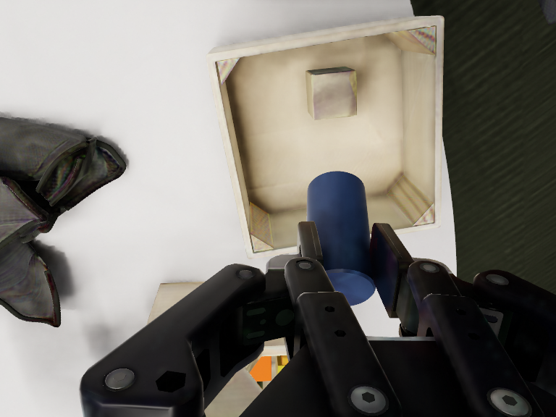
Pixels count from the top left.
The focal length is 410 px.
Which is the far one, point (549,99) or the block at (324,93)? point (549,99)
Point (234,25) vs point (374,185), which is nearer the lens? point (234,25)
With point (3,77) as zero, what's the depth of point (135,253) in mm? 61
